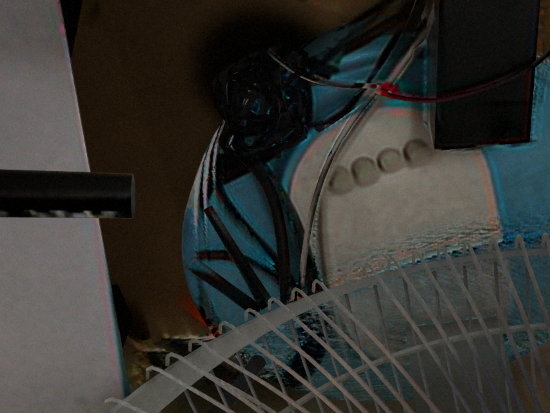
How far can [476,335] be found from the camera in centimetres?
25.4

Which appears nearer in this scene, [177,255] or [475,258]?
[475,258]

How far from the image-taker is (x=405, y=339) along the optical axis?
0.52 m

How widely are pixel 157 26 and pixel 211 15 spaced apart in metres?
0.03

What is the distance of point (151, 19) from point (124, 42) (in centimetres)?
2.3

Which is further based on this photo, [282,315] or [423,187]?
[423,187]

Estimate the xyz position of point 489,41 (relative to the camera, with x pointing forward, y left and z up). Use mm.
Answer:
(371, -104, 80)

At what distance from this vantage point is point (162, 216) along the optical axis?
0.54 meters

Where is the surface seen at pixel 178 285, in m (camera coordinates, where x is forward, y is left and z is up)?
(0.572, 0.072, -0.059)

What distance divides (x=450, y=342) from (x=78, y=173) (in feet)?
0.47

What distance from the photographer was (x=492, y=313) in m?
0.50

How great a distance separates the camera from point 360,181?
44.9cm

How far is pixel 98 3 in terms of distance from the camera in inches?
17.78

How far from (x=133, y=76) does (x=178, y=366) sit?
21.9 cm

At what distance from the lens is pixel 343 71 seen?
0.42 metres

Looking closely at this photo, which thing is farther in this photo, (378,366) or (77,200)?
(378,366)

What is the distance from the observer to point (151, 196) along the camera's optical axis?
20.78 inches
